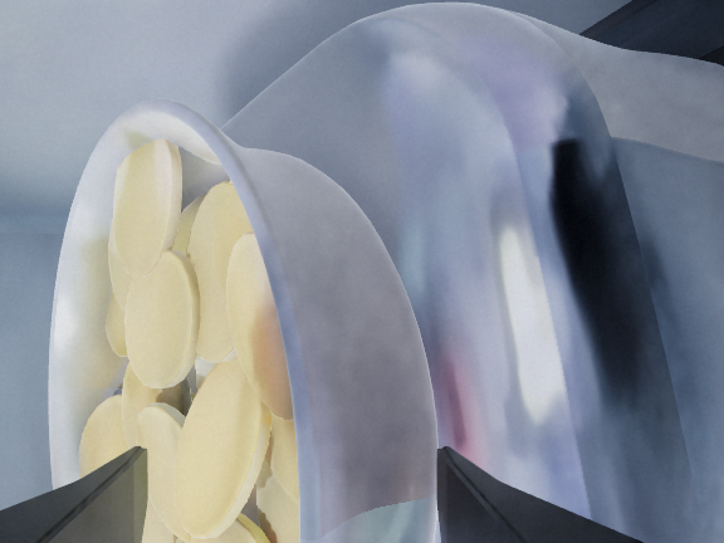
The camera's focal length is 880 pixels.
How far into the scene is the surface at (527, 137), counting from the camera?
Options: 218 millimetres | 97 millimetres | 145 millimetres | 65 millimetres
218 millimetres

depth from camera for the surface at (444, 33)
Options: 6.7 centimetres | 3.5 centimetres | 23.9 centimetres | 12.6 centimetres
23.9 centimetres

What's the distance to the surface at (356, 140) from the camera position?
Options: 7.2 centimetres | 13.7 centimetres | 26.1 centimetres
26.1 centimetres

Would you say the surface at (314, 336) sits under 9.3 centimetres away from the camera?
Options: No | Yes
No

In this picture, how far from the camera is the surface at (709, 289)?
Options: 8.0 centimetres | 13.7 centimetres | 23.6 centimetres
23.6 centimetres

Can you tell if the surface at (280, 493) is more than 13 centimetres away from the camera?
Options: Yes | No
Yes

